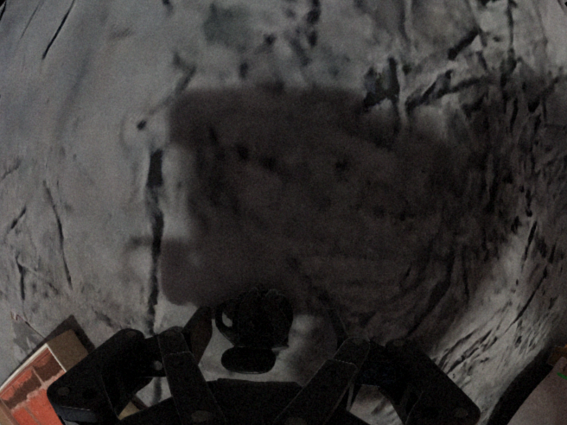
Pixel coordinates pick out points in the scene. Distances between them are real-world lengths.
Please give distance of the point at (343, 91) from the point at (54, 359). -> 34.0 cm
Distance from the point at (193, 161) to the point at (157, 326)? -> 12.3 cm
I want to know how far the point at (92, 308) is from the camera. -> 16.3 cm
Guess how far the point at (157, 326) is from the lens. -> 16.4 cm
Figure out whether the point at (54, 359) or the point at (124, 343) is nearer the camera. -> The point at (124, 343)
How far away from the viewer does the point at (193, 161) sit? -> 15.3 cm
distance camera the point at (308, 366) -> 16.5 cm
